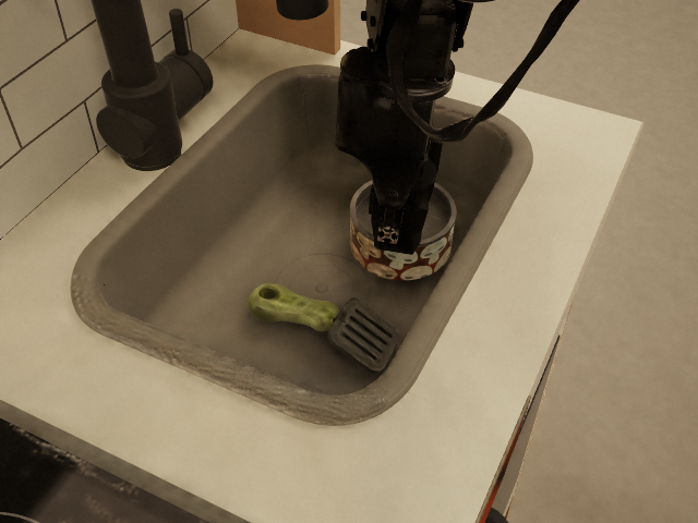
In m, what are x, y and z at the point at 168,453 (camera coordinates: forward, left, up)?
(0.339, 0.075, -0.080)

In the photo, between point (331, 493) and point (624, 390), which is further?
point (624, 390)

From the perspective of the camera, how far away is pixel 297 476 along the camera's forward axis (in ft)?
1.089

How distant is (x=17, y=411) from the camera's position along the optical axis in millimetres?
349

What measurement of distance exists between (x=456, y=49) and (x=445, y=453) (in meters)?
0.188

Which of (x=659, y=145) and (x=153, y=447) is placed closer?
(x=153, y=447)

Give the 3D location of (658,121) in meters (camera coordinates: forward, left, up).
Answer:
(1.623, -0.615, 0.279)

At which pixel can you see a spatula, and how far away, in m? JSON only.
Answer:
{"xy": [371, 351], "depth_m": 0.449}

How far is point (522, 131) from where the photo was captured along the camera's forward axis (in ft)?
1.586

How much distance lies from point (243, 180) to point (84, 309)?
15.5cm

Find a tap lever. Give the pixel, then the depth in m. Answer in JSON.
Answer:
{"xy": [180, 49], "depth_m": 0.465}

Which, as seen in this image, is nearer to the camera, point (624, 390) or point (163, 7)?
point (163, 7)

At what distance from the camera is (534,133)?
19.26 inches

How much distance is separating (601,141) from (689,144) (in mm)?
1210

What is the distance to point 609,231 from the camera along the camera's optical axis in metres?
1.406

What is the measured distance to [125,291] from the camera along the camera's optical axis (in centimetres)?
43.5

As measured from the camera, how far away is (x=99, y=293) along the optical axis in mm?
397

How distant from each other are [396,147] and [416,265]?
9.8 centimetres

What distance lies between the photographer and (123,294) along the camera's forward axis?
1.423ft
